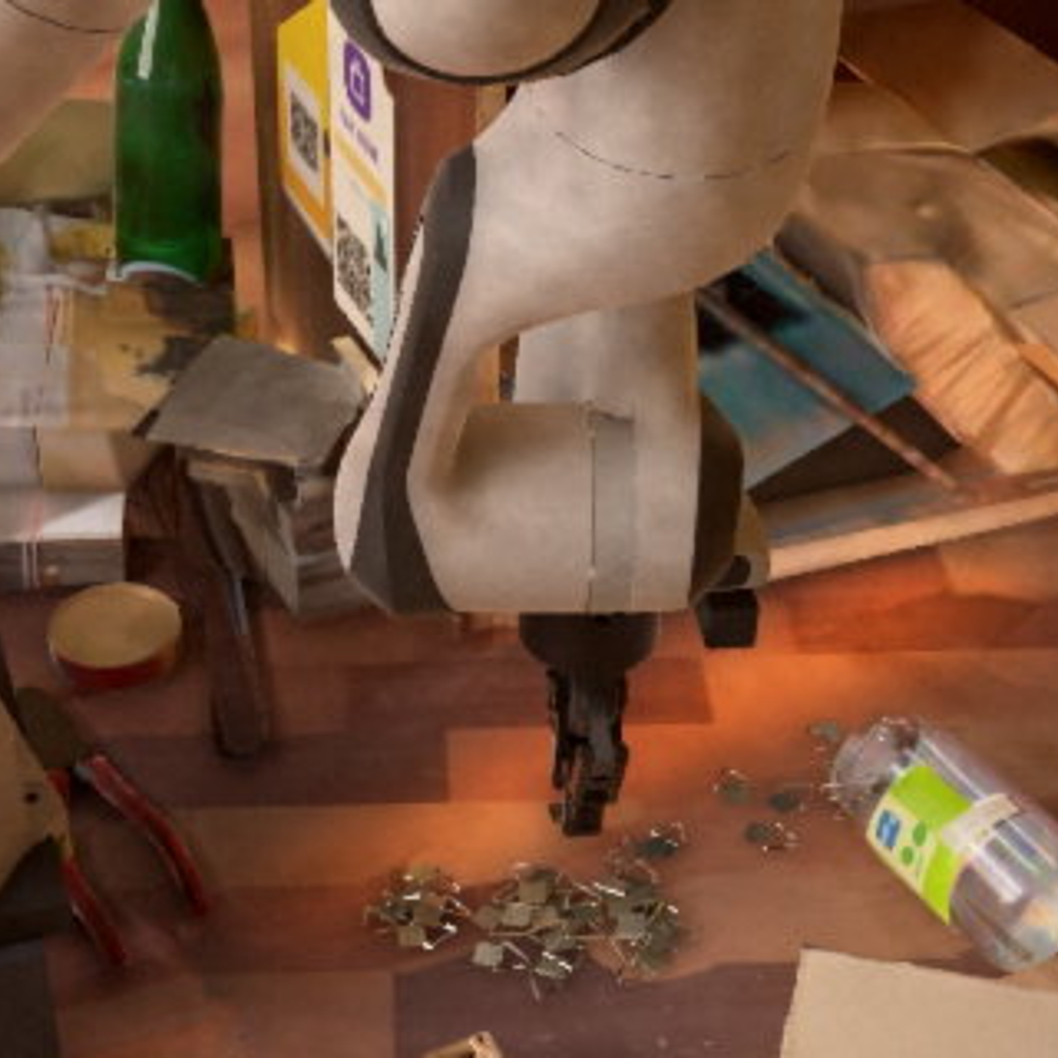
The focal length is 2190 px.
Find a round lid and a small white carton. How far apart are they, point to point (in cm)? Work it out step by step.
Round lid: pixel (133, 643), depth: about 132.4 cm
Small white carton: pixel (8, 527), depth: about 139.5 cm
Offset in the image plane: about 11.3 cm
Depth offset = 139.5 - 132.4 = 7.1 cm
Straight-line distance = sqrt(offset in the image plane^2 + depth offset^2) = sqrt(11.3^2 + 7.1^2) = 13.3 cm
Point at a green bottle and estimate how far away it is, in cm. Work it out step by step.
Pixel: (150, 97)
Edges: (113, 145), (224, 145)
Size in the image = 224 - 113 = 111 px
True size: about 7.4 cm
Depth = focal length * true size / size in the image = 2190 * 7.4 / 111 = 146.0 cm
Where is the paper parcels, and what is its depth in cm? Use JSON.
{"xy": [871, 219], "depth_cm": 129.4}
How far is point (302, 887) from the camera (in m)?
1.194
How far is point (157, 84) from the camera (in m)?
1.416
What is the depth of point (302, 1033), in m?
1.111
